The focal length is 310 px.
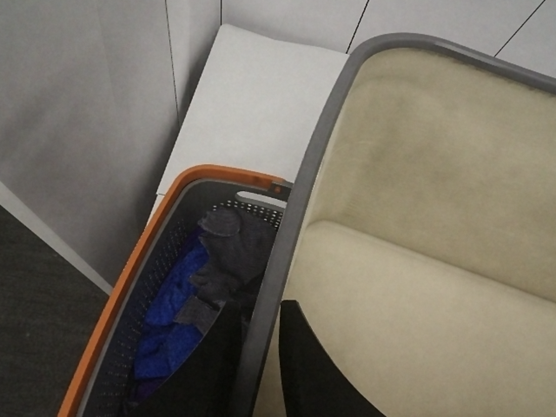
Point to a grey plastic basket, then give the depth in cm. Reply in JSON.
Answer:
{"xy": [183, 202], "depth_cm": 41.0}

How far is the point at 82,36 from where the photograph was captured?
0.32 metres

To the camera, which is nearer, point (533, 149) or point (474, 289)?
point (533, 149)

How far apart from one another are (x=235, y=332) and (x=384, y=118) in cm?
17.8

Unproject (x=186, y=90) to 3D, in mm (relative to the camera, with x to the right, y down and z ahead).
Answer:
(-239, -305, 789)

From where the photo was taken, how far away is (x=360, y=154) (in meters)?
0.25

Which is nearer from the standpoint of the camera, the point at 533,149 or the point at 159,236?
the point at 533,149

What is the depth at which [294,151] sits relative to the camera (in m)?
0.70

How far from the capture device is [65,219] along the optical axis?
399 millimetres

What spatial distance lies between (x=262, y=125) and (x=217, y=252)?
373mm

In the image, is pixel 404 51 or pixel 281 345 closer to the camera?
pixel 281 345

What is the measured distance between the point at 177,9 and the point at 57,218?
450mm

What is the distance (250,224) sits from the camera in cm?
47.1

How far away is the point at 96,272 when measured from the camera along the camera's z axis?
53.1 centimetres

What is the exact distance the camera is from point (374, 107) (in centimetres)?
20.7

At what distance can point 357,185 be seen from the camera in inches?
11.30

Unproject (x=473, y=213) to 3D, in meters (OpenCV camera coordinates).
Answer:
(0.168, 0.004, 0.268)

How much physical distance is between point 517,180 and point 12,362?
4.650 ft
